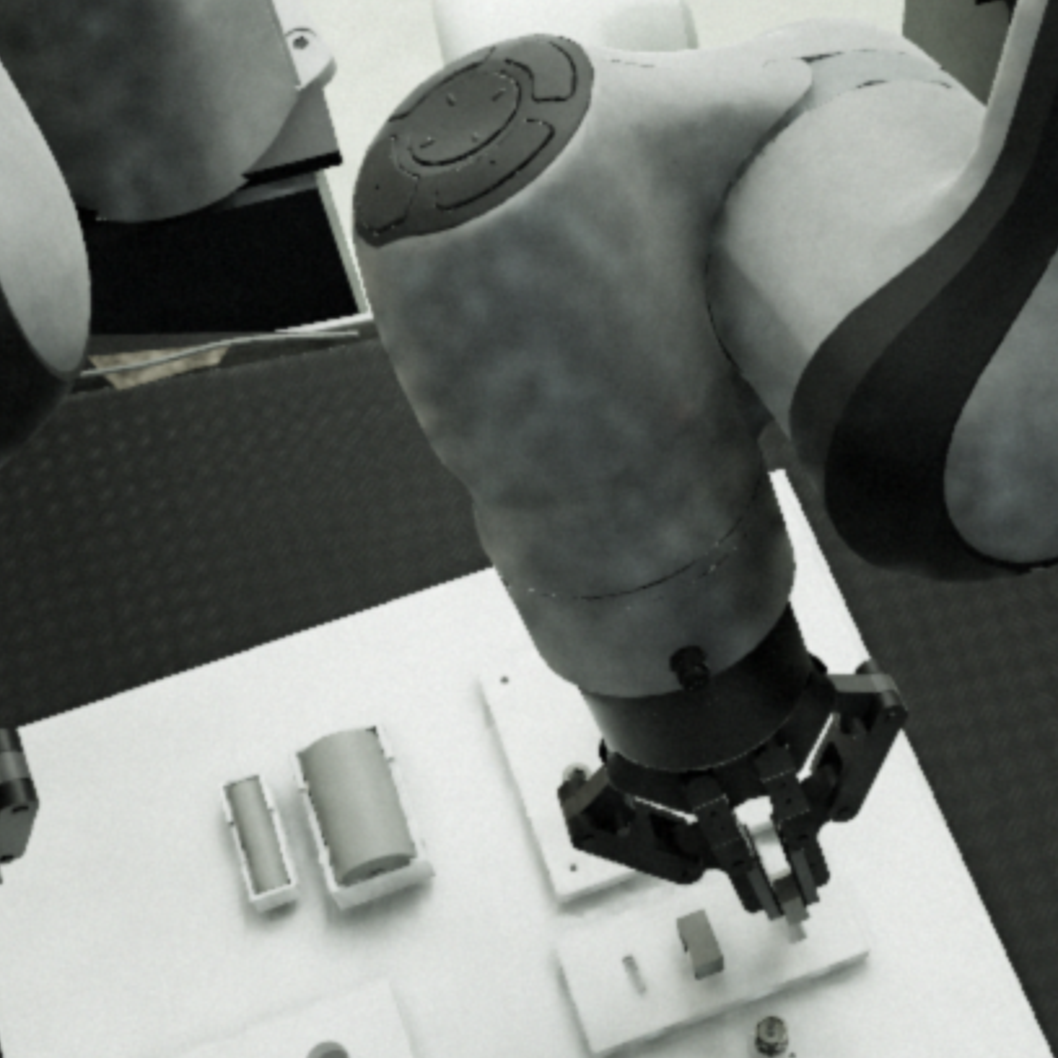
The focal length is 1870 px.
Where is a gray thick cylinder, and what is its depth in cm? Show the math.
Location: (359, 799)
Endpoints: (332, 734), (378, 870)
Size in pixels = √((378 - 332)² + (870 - 734)²) = 144 px
Real size ≈ 5.9 cm
Depth = focal length × real size / size in pixels = 1870 × 5.9 / 144 = 76.6 cm
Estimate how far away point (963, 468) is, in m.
0.433
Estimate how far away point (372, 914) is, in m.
0.757
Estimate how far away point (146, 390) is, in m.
0.871
